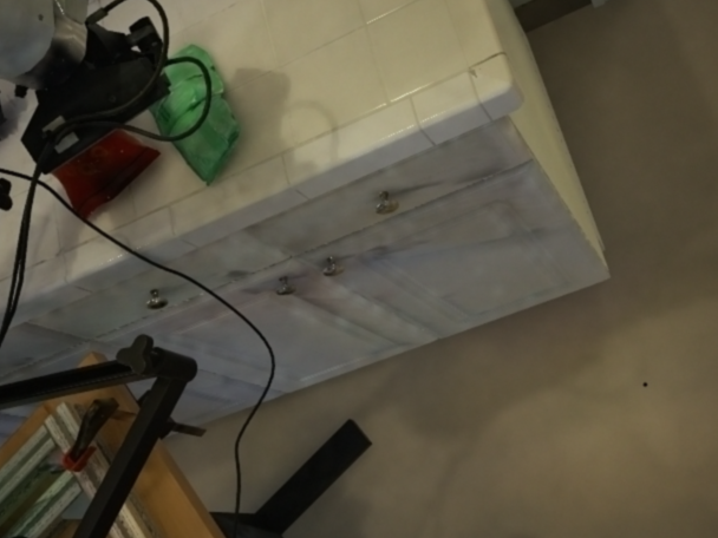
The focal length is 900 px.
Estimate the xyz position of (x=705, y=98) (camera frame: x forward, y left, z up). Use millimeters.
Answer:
(1747, -675, 332)

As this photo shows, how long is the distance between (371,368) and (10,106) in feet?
3.12

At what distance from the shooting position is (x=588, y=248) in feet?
4.76

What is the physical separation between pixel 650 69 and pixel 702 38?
113mm

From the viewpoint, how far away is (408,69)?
960 mm

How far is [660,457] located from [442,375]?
0.45 m

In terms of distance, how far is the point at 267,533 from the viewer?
71.04 inches

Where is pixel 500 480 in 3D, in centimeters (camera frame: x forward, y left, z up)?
(172.3, -27.0, -40.6)

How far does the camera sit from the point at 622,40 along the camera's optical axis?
184.7cm

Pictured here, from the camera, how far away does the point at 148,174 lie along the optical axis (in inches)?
42.14

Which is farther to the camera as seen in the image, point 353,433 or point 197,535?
point 353,433

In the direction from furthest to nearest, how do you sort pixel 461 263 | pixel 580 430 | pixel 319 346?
pixel 580 430
pixel 319 346
pixel 461 263

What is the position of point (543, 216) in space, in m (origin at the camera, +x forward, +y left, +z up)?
(1.270, -0.261, 0.074)

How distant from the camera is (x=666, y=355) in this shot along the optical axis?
1.66m

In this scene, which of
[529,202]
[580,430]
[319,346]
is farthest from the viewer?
[580,430]

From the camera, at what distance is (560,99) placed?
1.87 metres

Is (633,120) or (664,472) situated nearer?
(664,472)

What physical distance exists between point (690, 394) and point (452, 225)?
2.230 ft

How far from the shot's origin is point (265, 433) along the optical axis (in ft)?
6.42

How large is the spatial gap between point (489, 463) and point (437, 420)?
135mm

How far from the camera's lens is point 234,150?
3.369 ft

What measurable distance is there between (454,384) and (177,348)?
2.047 ft
